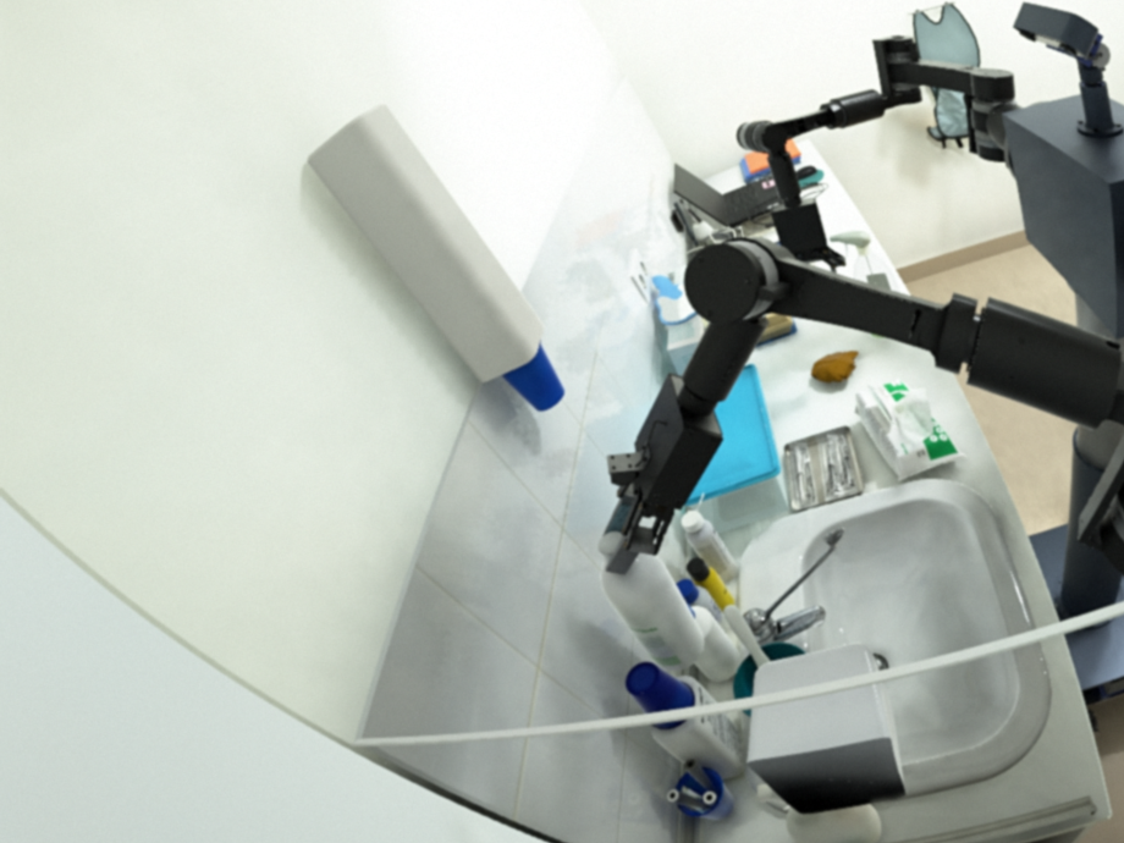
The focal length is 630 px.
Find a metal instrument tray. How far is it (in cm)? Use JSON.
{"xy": [815, 440], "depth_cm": 125.0}
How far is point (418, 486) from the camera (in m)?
0.59
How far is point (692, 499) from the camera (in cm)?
113.5
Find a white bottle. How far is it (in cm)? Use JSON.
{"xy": [721, 558], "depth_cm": 109.6}
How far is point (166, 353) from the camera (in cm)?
36.4
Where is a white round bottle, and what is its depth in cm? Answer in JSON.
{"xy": [682, 642], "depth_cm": 79.6}
